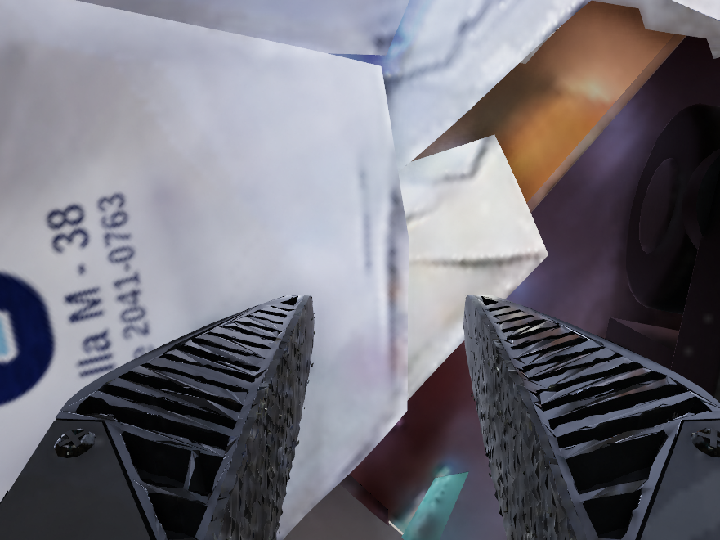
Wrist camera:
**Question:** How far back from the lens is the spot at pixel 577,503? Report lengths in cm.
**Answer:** 6.7 centimeters.

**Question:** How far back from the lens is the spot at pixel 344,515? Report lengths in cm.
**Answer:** 60.7 centimeters.

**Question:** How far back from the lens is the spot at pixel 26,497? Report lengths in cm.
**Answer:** 7.1 centimeters.

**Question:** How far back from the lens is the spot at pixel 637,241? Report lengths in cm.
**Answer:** 55.0 centimeters.

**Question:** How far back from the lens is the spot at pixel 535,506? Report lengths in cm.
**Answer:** 7.8 centimeters.

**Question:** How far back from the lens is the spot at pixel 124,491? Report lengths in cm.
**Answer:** 7.1 centimeters.

